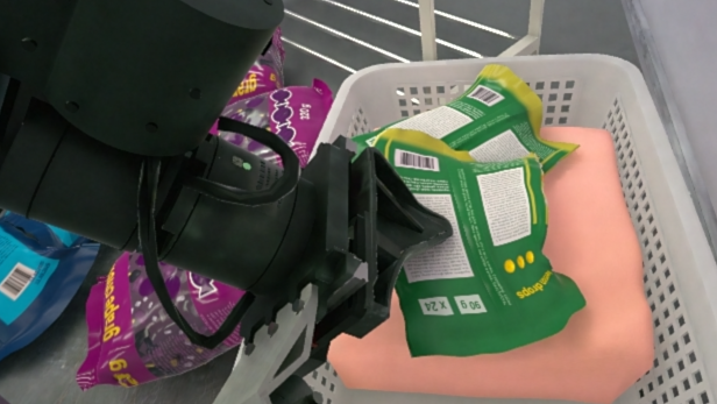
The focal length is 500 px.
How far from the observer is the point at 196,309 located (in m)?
0.356

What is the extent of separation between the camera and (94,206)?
0.590 ft

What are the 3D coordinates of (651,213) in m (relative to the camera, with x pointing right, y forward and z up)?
(0.196, 0.322, -0.008)

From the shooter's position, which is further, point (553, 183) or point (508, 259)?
point (553, 183)

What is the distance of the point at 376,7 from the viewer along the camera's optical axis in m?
0.791

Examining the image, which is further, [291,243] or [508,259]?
[508,259]

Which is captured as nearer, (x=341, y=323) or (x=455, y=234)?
(x=341, y=323)

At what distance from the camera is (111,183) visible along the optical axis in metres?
0.179

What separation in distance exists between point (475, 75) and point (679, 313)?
27.4cm

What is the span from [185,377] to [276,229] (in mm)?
254

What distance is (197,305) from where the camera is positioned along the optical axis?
35.6 cm

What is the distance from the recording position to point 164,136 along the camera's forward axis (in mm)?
162

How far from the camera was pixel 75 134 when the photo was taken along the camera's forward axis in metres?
0.173

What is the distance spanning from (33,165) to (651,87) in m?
0.616

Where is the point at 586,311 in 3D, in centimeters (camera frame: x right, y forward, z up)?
(14.0, 29.7, -6.7)

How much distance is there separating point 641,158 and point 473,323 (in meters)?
0.192

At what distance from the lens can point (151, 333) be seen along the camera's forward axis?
356 millimetres

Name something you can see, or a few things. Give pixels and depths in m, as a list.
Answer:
- green candy bag [488,299]: 0.277 m
